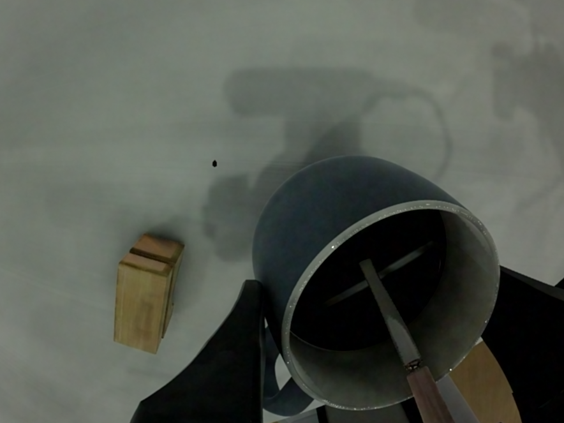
Input: How much must you move, and which ways, to put your fingers on the wooden block at (141, 318)?
Output: 11.3 cm left, 5.5 cm down, 4.9 cm forward
